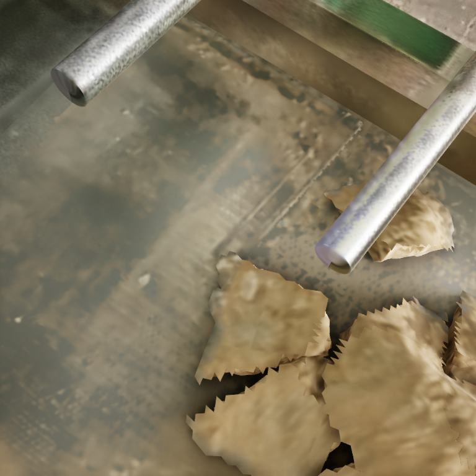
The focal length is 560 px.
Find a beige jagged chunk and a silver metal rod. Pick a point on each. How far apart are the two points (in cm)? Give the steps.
Beige jagged chunk: pixel (370, 394), depth: about 27.3 cm
Silver metal rod: pixel (396, 175), depth: about 26.3 cm
Offset across the image: about 10.5 cm
Depth offset = 27.3 - 26.3 = 1.0 cm
Total distance = sqrt(offset across the image^2 + depth offset^2) = sqrt(10.5^2 + 1.0^2) = 10.5 cm
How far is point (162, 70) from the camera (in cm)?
38.7
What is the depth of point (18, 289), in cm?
32.7
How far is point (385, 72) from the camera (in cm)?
33.2
